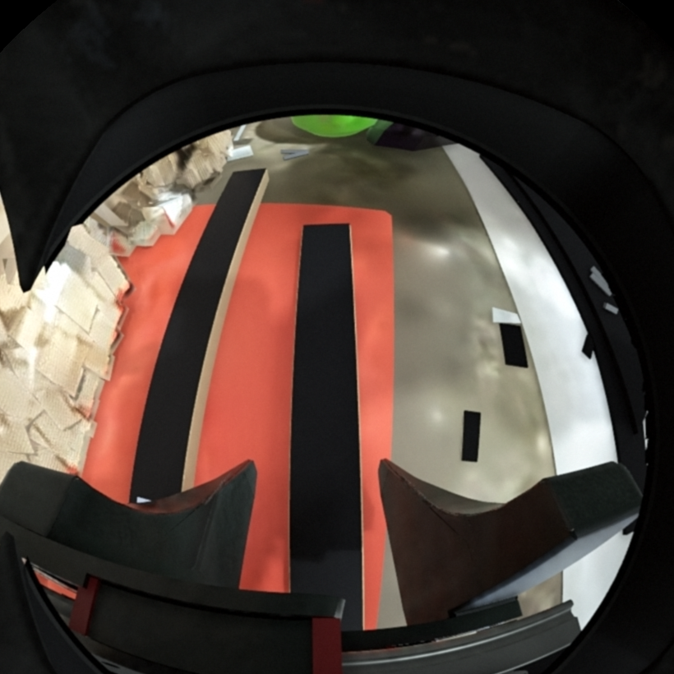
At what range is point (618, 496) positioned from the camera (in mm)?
29

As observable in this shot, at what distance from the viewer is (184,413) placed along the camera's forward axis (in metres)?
0.18

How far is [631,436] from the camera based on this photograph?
16.4 centimetres

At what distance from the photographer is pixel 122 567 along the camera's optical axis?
0.074 feet

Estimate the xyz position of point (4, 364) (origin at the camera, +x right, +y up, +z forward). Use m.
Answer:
(-0.198, -0.010, 0.113)

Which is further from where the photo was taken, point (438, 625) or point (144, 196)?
point (144, 196)

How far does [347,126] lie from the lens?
33.9 cm

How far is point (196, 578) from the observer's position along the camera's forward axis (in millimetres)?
63

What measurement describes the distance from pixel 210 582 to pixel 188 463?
0.358ft

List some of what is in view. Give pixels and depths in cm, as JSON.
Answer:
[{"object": "black wooden slat", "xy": [335, 522], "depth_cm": 14.6}]

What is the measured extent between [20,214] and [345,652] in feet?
0.15

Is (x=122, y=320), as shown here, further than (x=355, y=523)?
Yes

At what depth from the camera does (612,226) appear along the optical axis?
1.2cm

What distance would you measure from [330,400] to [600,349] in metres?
0.23

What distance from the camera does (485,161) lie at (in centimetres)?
33.6

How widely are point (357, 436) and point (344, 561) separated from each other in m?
0.07

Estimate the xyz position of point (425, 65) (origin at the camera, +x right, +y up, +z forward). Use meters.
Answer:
(0.006, 0.019, 0.016)

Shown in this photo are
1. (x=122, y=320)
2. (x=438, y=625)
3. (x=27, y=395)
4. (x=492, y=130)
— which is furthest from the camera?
(x=122, y=320)
